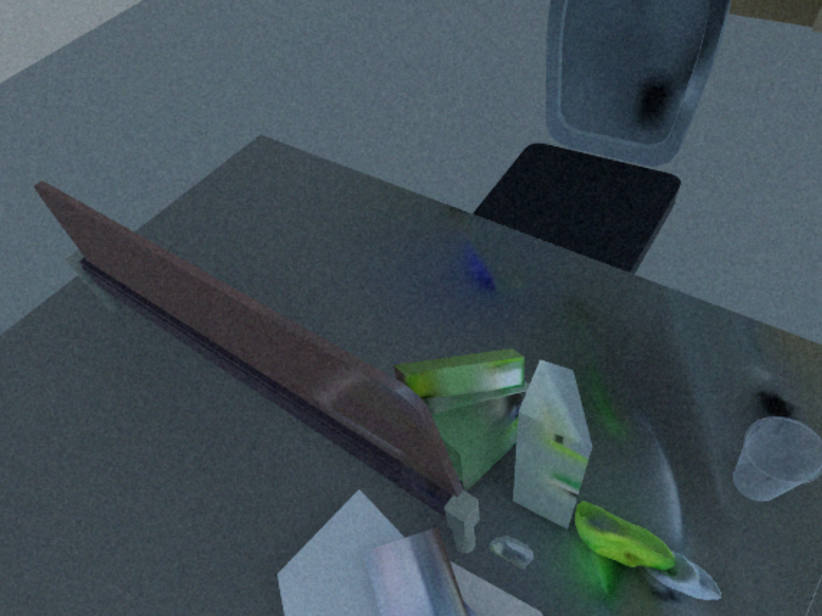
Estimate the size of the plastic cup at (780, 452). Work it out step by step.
Real span ≈ 11.6 cm
Edge pixels: (733, 474), (818, 435)
Apparent span = √((818 − 733)² + (474 − 435)²) = 94 px
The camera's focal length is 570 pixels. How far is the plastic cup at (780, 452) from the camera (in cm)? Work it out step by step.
Distance from the camera = focal length × real span ÷ apparent span = 570 × 11.6 ÷ 94 = 70.3 cm
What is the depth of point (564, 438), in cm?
60.8
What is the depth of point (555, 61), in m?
1.54
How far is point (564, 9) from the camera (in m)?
1.43
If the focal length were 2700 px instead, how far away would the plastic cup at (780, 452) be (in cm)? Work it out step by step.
Distance from the camera = focal length × real span ÷ apparent span = 2700 × 11.6 ÷ 94 = 333.2 cm
